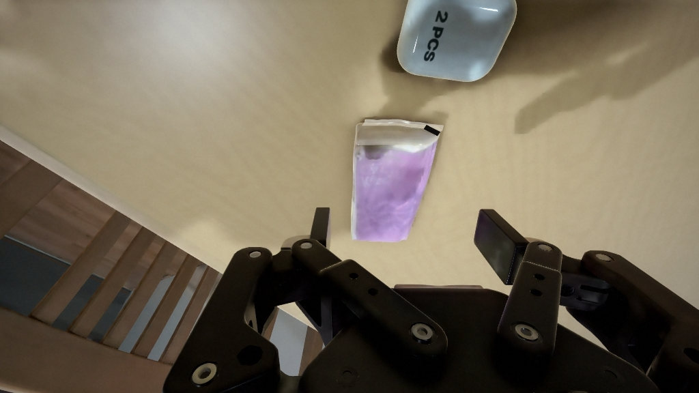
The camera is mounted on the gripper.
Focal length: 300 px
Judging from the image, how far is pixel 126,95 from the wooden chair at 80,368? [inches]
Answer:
~15.3 in
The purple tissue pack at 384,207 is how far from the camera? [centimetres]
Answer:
~23.0 cm
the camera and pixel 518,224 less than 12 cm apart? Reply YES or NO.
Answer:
NO
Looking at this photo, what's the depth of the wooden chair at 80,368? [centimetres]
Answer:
~37.1 cm
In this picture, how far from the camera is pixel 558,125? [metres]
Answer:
~0.203 m
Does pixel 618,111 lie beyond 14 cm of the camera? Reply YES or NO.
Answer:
YES
